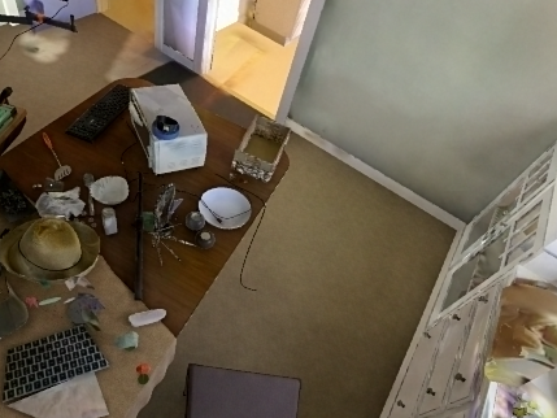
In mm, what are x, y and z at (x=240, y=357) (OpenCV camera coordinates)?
(-212, 805, 2022)

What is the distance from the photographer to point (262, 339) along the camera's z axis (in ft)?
6.957

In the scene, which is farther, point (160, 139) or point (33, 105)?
point (33, 105)

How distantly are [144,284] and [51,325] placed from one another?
0.314 m

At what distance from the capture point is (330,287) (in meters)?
2.462

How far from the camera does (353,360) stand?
2.187 m

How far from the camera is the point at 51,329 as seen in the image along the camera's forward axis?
1.148 metres

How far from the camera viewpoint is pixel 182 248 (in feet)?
4.831

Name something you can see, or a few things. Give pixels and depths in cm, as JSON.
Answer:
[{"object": "tan hat", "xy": [24, 253], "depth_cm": 119.9}, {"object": "black keyboard", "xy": [90, 131], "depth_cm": 170.7}, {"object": "chair", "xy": [229, 412], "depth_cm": 143.0}, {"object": "white furniture", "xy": [468, 390], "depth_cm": 144.6}]

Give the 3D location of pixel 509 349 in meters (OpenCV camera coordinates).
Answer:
(0.788, 0.494, 1.370)

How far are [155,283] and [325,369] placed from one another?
120.1 centimetres

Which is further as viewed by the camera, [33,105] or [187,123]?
[33,105]

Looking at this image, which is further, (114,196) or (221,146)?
(221,146)

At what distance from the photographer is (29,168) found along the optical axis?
5.009 feet

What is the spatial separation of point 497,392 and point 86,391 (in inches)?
51.92

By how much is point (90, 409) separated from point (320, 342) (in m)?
1.415

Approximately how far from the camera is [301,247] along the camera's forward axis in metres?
2.607

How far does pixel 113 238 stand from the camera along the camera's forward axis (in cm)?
142.2
